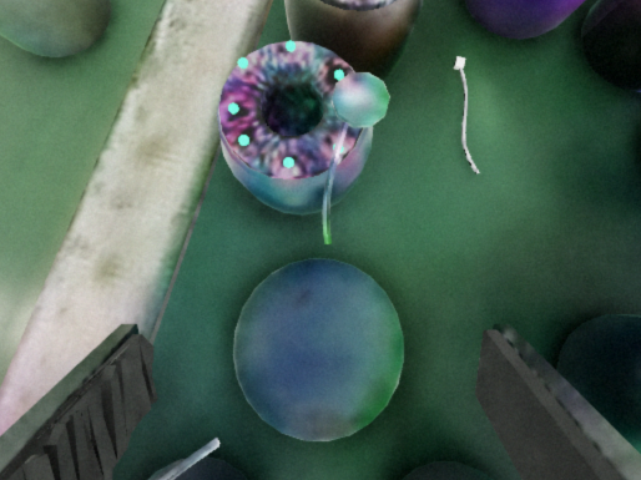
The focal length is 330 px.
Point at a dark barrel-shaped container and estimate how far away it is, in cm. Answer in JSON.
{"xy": [287, 109], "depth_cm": 10.4}
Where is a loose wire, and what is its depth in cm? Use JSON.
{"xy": [459, 66], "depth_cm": 14.6}
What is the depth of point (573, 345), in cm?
11.9
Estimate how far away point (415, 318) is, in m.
0.128
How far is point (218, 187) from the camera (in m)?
0.138
